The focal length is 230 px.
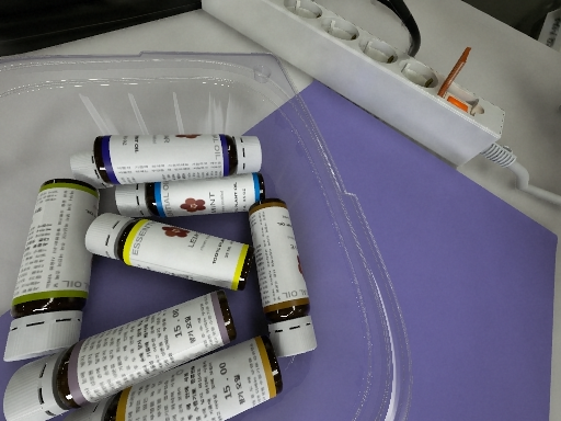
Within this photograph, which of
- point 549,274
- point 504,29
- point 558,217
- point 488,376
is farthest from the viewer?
point 504,29

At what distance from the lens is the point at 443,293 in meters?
0.15

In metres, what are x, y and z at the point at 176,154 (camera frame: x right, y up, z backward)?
(-0.051, 0.028, -0.114)

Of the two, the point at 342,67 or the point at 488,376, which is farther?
the point at 342,67

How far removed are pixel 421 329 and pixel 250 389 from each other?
0.11m

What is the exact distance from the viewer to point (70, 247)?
4.12 inches

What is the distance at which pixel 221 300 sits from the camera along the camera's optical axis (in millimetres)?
104

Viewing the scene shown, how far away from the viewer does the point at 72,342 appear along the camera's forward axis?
3.74 inches

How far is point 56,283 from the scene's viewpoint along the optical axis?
96mm

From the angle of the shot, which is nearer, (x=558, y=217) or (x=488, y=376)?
(x=488, y=376)

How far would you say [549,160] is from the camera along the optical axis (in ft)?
0.84

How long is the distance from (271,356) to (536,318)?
192 millimetres

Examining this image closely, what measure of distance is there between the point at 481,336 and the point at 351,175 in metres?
0.14

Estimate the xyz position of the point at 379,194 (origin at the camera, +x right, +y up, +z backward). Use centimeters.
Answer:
(7.9, 1.3, -18.4)

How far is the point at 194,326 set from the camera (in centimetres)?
9.6

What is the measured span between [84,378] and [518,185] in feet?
1.10

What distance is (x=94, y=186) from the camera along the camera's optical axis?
13.0 centimetres
